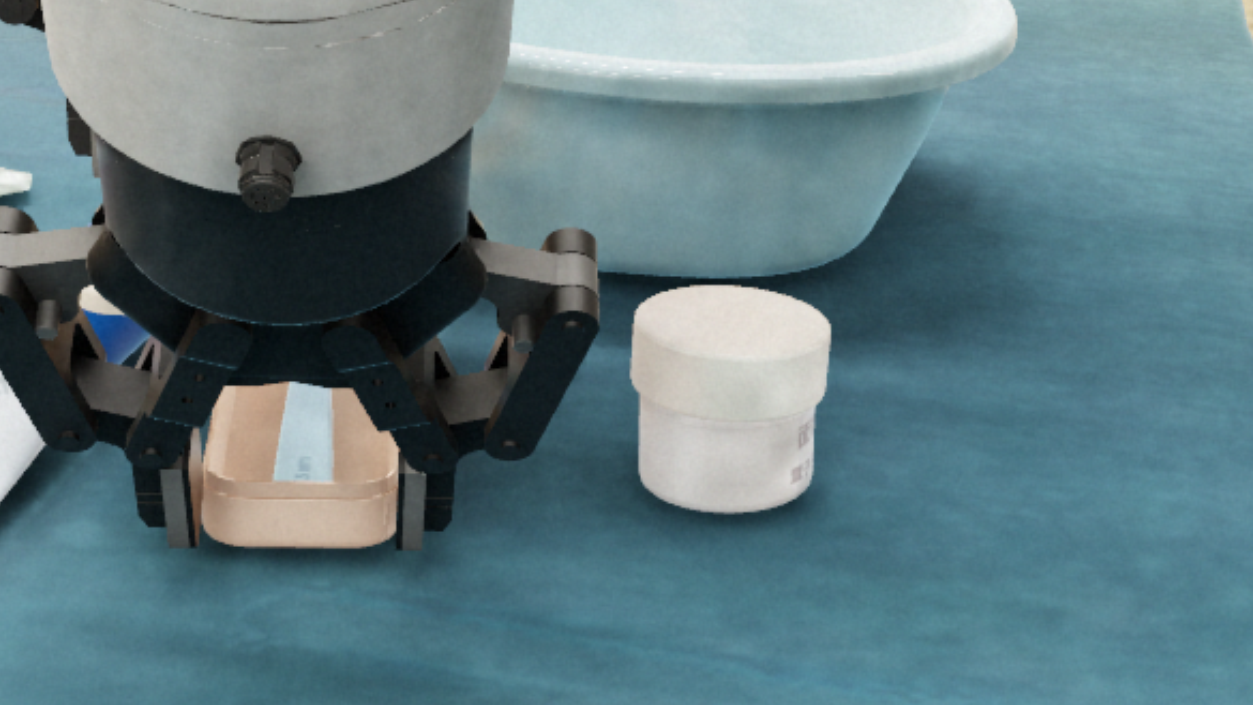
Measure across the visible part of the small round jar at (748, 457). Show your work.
Real size ≈ 4.8 cm
Edges: (638, 451), (813, 462)
Apparent size = sqrt((813 - 638)^2 + (462 - 451)^2) = 175 px
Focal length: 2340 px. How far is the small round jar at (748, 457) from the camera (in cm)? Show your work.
Distance from the camera = focal length * real size / apparent size = 2340 * 4.8 / 175 = 64.2 cm
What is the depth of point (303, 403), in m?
0.650
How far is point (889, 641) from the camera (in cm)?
57.7
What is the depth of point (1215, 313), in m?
0.817
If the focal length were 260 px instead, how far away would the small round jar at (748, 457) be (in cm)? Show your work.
Distance from the camera = focal length * real size / apparent size = 260 * 4.8 / 175 = 7.1 cm
